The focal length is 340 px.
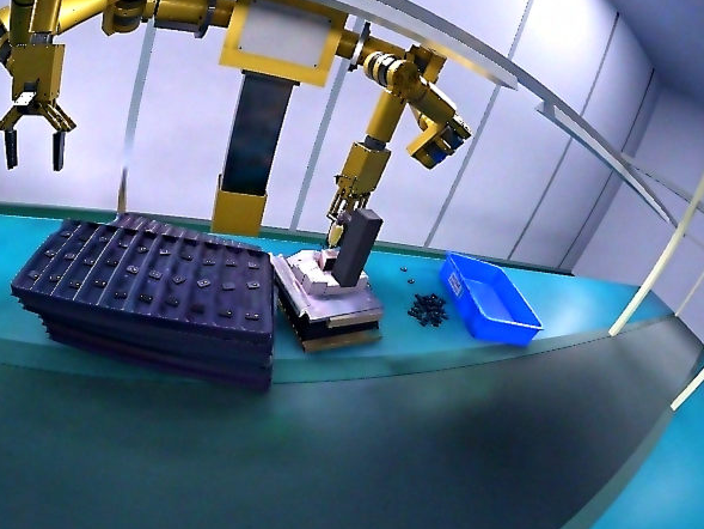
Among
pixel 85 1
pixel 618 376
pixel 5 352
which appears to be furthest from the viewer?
pixel 618 376

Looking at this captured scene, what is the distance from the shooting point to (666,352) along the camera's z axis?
123.2cm

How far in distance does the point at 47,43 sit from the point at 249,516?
72.8 cm

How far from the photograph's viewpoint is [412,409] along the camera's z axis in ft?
1.781

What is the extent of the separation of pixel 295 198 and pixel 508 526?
2216 mm

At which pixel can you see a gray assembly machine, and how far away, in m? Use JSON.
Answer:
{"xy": [328, 297], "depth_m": 0.598}

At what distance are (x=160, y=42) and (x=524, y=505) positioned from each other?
2.352m

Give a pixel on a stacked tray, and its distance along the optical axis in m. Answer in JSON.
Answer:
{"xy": [152, 356], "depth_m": 0.407}

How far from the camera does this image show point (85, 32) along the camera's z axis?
1174 millimetres

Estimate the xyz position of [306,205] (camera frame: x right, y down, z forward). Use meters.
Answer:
(-0.322, -0.421, 2.379)

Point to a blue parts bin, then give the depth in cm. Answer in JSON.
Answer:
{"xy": [482, 283], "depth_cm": 104.9}

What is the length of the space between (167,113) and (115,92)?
1.209ft

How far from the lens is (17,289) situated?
0.282 meters

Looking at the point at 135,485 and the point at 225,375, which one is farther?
the point at 225,375

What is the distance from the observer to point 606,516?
404 mm

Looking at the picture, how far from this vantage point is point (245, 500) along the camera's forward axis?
32.9 cm

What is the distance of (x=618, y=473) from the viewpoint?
505 millimetres

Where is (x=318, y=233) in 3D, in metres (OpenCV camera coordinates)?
(-0.253, -0.230, 2.555)

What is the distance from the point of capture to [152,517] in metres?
0.263

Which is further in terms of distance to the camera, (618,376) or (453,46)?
(618,376)
